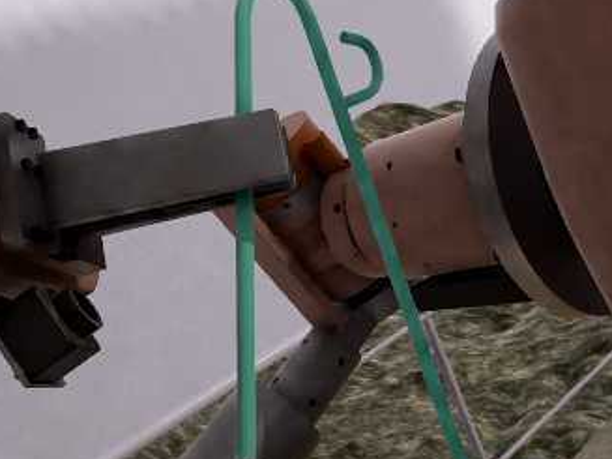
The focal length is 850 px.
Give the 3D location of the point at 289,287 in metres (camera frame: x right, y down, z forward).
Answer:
(-0.011, 0.040, 0.587)

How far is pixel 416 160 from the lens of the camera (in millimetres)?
483

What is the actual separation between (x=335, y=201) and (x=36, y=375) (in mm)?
303

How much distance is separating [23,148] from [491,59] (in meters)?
0.234

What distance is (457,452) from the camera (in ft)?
1.028

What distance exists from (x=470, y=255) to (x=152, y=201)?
0.258 metres

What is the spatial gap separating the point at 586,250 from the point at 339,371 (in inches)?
10.24

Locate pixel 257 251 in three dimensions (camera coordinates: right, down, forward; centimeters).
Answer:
(-3.2, 1.5, 57.7)

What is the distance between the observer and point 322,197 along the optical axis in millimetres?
553

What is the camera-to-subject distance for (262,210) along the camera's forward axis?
0.572 meters

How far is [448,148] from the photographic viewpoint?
1.523 feet

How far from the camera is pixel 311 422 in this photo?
0.545 metres

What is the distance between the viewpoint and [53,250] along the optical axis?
26.6cm

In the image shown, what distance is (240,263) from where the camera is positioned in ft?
0.879

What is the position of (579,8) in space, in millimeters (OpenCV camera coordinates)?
(100, -81, 301)

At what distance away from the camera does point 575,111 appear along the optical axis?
0.320 meters
